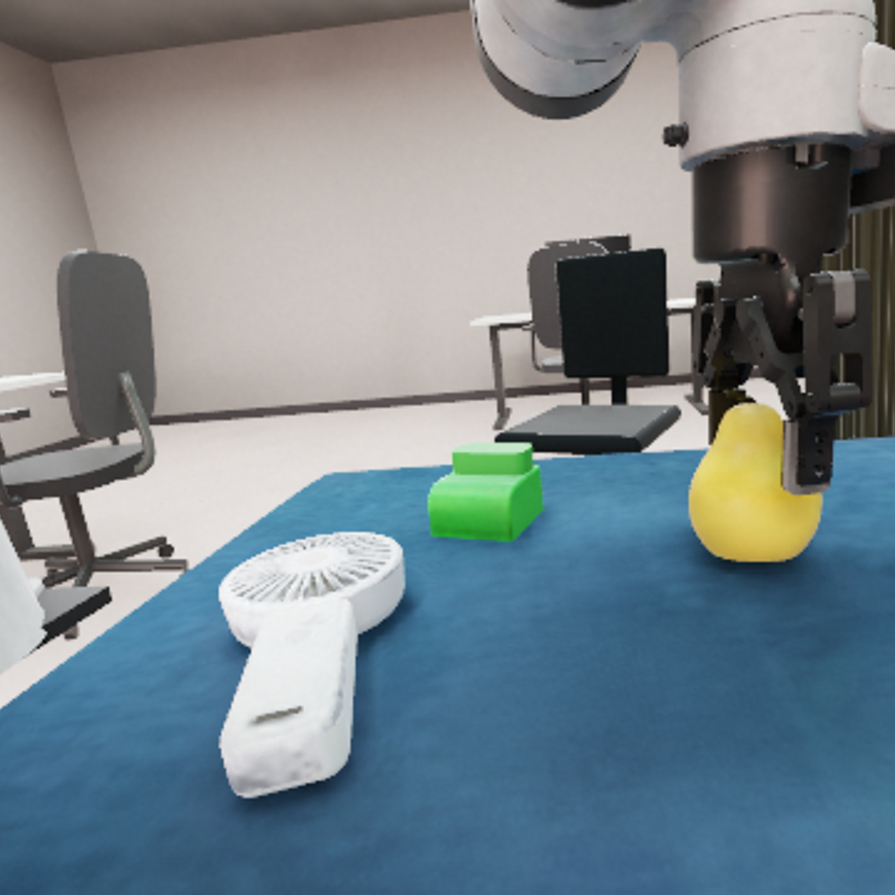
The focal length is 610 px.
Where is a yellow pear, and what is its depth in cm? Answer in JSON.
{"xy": [737, 500], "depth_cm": 31.9}
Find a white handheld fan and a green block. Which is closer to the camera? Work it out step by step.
White handheld fan: pixel (297, 617), depth ≈ 27.6 cm
Green block: pixel (476, 508), depth ≈ 41.0 cm
Depths: 27.6 < 41.0
Closer: white handheld fan
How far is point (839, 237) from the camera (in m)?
0.286
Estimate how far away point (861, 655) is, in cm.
25.6
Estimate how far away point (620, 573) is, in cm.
34.9
